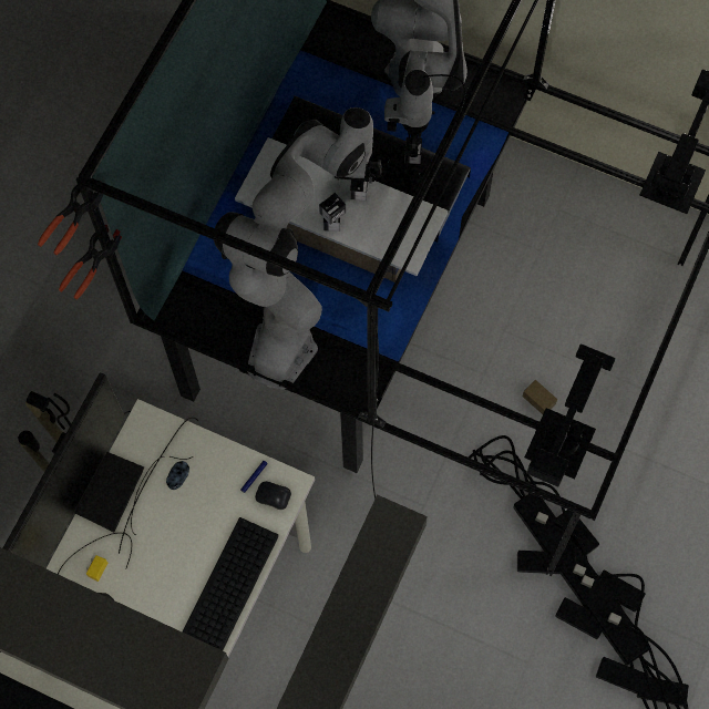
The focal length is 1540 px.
depth reading for the keyboard at x=222, y=600 - 414cm
real distance the monitor at x=109, y=485 to the black box at x=330, y=214 - 97cm
true distance the keyboard at x=222, y=600 to the mouse at x=273, y=499 - 31cm
point x=267, y=381 range from camera - 436cm
camera range to point x=170, y=181 - 418cm
